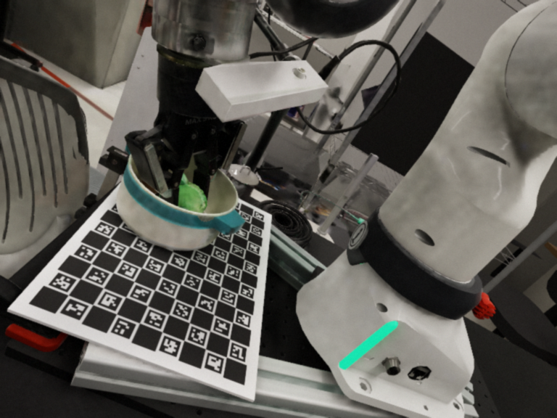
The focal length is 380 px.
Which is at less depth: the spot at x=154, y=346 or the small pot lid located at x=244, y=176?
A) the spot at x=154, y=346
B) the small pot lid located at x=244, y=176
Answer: A
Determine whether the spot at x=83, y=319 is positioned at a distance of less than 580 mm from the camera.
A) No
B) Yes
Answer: B
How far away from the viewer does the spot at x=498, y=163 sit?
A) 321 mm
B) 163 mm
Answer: A
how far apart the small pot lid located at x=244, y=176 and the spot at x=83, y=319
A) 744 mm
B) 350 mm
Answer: B
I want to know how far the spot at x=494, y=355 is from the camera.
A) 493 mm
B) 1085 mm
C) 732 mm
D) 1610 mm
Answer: C
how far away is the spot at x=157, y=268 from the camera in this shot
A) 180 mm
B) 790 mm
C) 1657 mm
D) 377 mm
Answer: D
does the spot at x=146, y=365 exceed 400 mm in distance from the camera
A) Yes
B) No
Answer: B
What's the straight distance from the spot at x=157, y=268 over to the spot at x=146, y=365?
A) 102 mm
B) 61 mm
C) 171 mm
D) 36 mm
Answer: A
